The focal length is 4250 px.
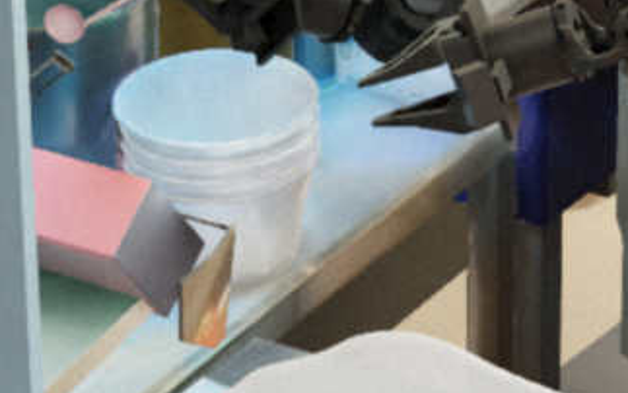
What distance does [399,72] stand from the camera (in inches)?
121.87

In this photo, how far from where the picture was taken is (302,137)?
3.488 metres

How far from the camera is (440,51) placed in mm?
3074

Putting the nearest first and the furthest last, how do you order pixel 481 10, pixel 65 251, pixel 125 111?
pixel 65 251, pixel 481 10, pixel 125 111

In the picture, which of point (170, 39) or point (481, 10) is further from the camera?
point (170, 39)

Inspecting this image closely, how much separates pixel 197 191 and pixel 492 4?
0.286 metres

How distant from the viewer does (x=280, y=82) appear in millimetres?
3578

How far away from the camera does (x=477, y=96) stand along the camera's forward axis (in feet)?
9.875

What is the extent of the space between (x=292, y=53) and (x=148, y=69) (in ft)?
0.712

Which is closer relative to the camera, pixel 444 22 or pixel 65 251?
pixel 65 251

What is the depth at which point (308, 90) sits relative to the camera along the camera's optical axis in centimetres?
354.1

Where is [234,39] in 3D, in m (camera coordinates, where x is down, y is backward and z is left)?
(-0.125, -3.383, 0.064)

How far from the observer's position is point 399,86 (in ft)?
12.632

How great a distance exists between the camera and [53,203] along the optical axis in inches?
111.01

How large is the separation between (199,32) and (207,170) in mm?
259

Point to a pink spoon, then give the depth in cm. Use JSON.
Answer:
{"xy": [72, 26], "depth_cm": 340.7}

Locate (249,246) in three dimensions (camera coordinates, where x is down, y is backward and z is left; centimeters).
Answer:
(4.1, -351.5, 5.3)

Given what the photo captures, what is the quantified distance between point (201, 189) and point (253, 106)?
5.89 inches
